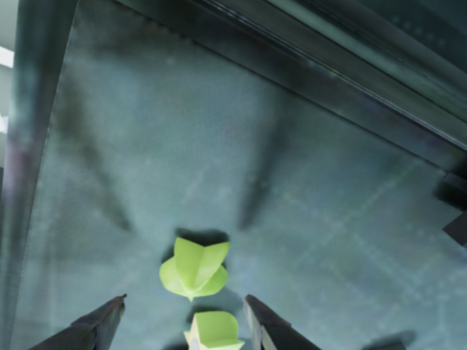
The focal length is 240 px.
Distance from the fingertips to the green toy at pixel (208, 328): 0.064 m.
Along the tool axis, the green star shaped toy at pixel (206, 275) sits beyond the tool tip by 0.008 m.
The camera is separated from pixel (318, 242) by 0.152 m.
Seen from the wrist camera, the green star shaped toy at pixel (206, 275) is offset from the fingertips by 0.012 m to the right.
The approach depth from the fingertips to pixel (110, 245) is about 0.027 m.
Moving straight along its axis, the tool tip reaches the level of pixel (399, 138) after 0.009 m.
From the wrist cam's viewpoint, getting the tool on pixel (318, 242) means going up.
